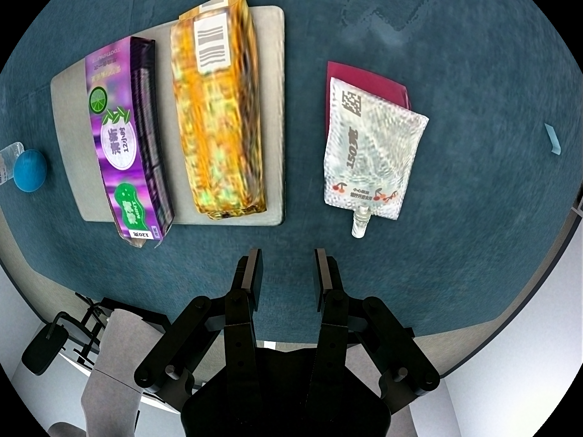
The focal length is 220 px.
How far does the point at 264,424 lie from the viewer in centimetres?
5.6

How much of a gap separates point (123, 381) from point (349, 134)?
49.1 cm

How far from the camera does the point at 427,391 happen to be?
0.06 meters

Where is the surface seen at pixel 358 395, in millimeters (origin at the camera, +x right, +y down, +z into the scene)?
(26, 69, 65)

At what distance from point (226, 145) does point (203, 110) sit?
3.1 centimetres

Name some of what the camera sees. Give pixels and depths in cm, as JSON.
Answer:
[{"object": "purple box", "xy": [109, 110], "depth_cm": 12.4}, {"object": "golden yellow snack package", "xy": [196, 43], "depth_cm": 10.8}, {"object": "white spouted pouch", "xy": [372, 112], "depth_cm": 15.0}, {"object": "blue ball", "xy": [42, 165], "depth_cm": 17.4}]

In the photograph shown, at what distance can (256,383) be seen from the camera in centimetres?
6.4

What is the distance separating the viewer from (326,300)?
10.7 cm

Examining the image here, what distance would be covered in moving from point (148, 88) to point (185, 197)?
11.6 cm

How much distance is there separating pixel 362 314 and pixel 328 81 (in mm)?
181

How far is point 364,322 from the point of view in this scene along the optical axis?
10.4 centimetres

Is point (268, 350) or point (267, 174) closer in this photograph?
point (268, 350)

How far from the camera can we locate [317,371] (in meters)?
0.07

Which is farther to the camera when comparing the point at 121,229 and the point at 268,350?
the point at 121,229

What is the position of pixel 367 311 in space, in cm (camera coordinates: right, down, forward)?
(3.7, 4.6, 10.0)

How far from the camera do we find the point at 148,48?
0.403ft

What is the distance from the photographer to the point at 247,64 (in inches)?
4.90

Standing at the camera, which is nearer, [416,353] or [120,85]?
[416,353]
